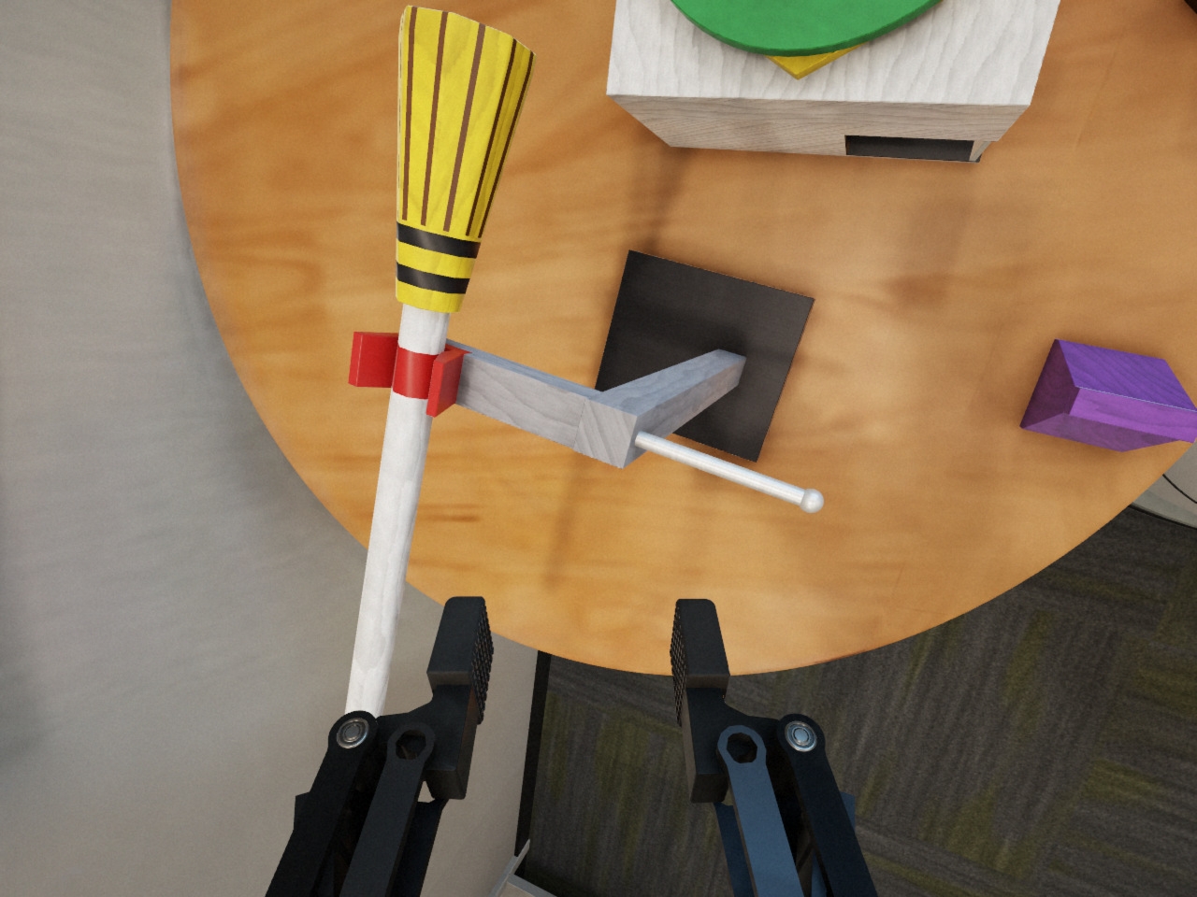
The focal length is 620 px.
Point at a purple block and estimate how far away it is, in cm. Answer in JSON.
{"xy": [1093, 390], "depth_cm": 21.2}
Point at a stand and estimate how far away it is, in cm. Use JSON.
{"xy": [685, 330], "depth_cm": 29.6}
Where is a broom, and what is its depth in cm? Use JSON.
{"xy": [468, 70], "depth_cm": 12.6}
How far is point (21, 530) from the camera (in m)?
0.392
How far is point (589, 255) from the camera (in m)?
0.319
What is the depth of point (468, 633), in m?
0.115
